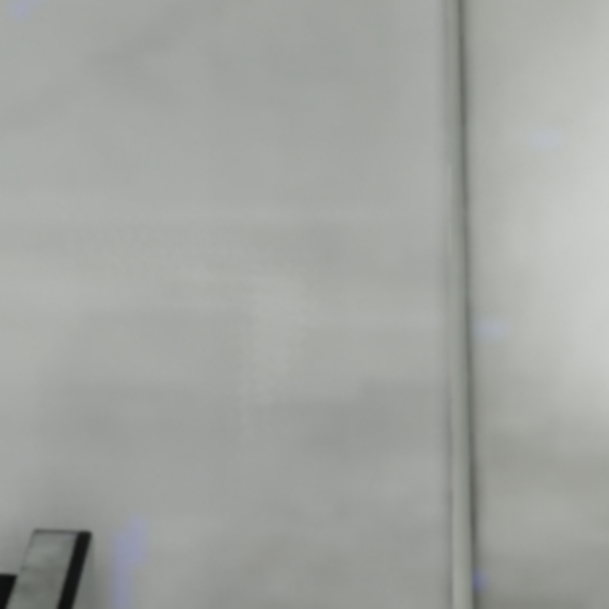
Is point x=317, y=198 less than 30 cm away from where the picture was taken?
Yes.

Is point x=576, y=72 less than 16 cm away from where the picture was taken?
No.

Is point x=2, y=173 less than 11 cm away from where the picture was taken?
No.

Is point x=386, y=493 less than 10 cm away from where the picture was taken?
No.

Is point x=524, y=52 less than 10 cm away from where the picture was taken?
No.

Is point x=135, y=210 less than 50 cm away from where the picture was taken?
Yes.

